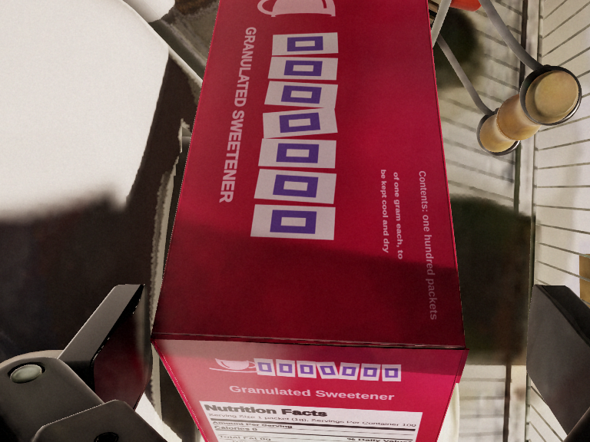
Range to the spot at pixel (96,219)?
Answer:
about 15.5 centimetres
Let me know the depth of the spot at pixel (153,425).
Answer:
about 18.5 centimetres
Quick one: depth of the spot at pixel (588,126)?
Answer:
about 89.9 centimetres
From this vantage point, how far off is the spot at pixel (24,100)?
Answer:
about 13.7 centimetres
